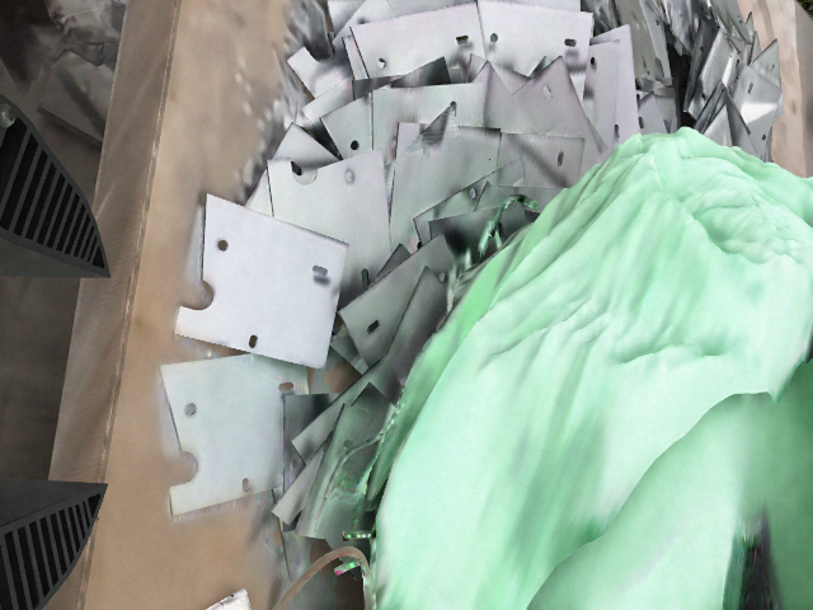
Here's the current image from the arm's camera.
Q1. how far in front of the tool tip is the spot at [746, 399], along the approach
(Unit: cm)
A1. approx. 13.3 cm

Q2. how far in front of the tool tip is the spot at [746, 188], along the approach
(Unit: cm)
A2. approx. 15.5 cm

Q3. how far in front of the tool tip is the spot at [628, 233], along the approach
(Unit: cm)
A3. approx. 13.4 cm

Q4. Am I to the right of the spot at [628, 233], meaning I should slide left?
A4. no

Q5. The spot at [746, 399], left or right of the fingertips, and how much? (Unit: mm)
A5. right by 182 mm

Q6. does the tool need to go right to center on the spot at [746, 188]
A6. yes

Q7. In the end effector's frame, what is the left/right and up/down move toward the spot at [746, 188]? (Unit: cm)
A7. right by 19.1 cm, up by 7.2 cm

